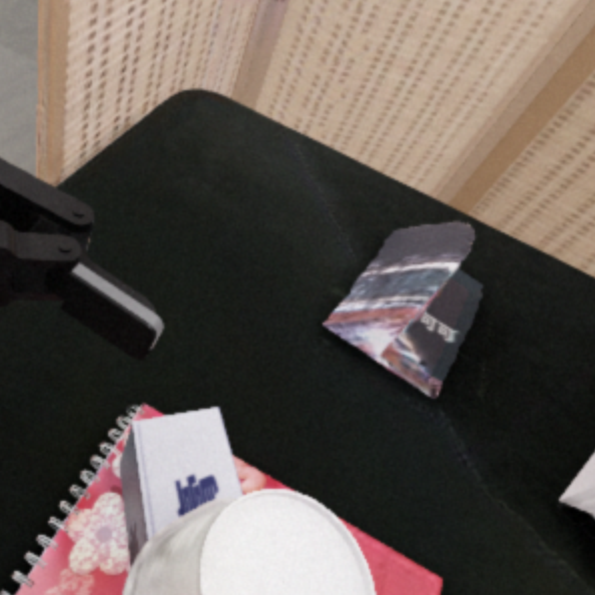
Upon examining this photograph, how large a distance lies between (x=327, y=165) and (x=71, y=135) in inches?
12.17

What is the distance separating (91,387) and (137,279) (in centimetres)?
10.4

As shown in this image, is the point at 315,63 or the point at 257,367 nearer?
the point at 257,367

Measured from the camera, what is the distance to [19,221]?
0.578ft

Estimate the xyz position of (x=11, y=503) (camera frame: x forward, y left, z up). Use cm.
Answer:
(22.8, 15.7, -11.2)

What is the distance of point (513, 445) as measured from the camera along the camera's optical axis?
413 mm

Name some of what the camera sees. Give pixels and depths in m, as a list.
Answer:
- dark printed packet [417, 305]: 0.365 m

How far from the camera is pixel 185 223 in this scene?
431 millimetres

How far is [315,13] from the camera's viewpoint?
85.1 centimetres

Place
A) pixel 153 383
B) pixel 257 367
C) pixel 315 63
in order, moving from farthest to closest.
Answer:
pixel 315 63, pixel 257 367, pixel 153 383

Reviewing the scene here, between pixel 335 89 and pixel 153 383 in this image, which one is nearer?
pixel 153 383

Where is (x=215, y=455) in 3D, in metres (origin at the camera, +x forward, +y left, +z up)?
(0.233, 0.043, -0.078)

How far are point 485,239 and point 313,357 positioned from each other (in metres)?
0.281

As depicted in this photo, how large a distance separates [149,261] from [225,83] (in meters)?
0.564

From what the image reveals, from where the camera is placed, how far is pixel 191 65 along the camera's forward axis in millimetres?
737

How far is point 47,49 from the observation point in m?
0.482

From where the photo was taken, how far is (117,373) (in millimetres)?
309

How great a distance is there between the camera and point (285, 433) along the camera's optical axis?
1.099 ft
